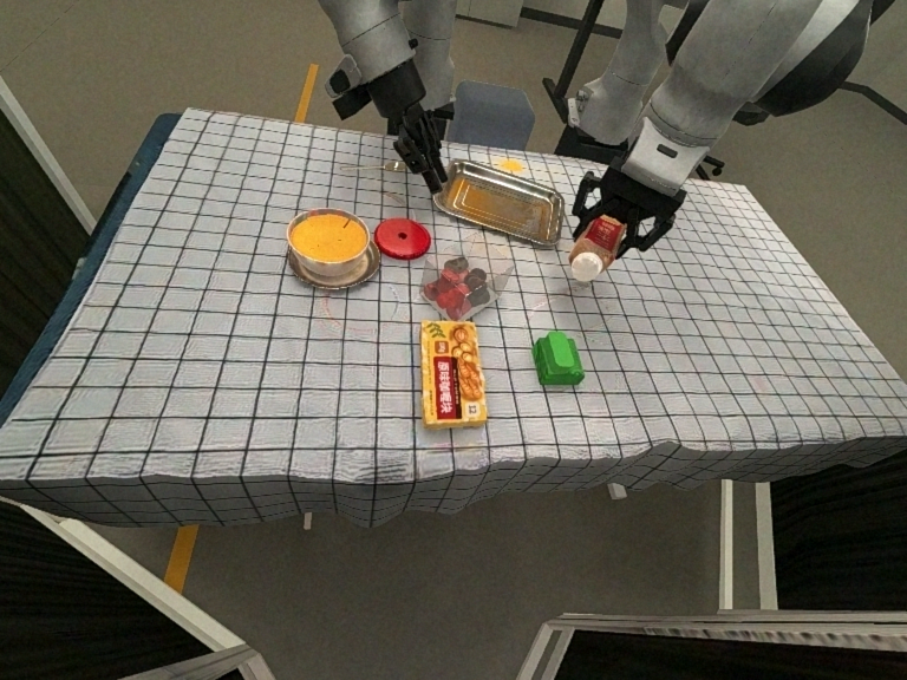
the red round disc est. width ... 9.9 cm
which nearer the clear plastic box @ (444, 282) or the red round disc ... The clear plastic box
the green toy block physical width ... 6.5 cm
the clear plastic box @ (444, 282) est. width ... 13.4 cm
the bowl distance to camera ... 55.6 cm
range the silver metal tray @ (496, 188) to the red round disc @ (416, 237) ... 26.2 cm
